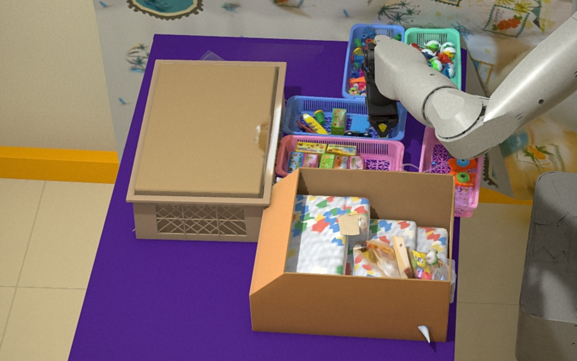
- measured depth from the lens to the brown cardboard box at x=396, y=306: 311 centimetres
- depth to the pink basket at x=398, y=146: 352 centimetres
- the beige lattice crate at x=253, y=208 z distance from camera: 332 centimetres
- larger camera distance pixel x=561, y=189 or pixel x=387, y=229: pixel x=561, y=189
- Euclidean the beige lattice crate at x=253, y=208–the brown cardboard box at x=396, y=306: 40 centimetres
